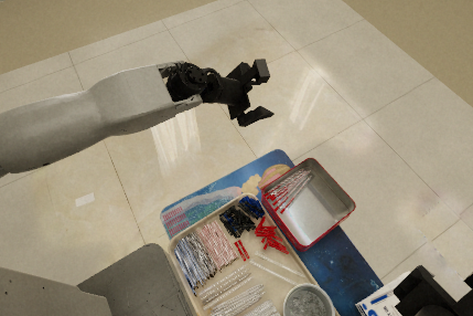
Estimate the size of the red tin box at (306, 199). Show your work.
Physical size ≈ 19.5 cm
Edge pixels: (285, 172), (330, 231)
Size in pixels = √((330 − 285)² + (231 − 172)²) = 74 px
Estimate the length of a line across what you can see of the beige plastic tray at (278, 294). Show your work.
Physical size ≈ 27.6 cm
Edge pixels: (191, 304), (288, 243)
Size in pixels = √((288 − 191)² + (304 − 243)²) = 115 px
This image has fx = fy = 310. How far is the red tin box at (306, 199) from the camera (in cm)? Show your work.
Depth = focal length × physical size / size in pixels = 310 × 19.5 / 74 = 81.7 cm
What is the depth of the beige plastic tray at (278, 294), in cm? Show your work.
Depth = focal length × physical size / size in pixels = 310 × 27.6 / 115 = 74.4 cm
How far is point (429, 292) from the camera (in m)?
0.428
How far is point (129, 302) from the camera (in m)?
0.941
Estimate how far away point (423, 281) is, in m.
0.434
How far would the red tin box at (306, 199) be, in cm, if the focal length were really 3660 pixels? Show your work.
Depth = focal length × physical size / size in pixels = 3660 × 19.5 / 74 = 964.5 cm
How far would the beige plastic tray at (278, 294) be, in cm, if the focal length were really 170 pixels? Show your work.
Depth = focal length × physical size / size in pixels = 170 × 27.6 / 115 = 40.8 cm
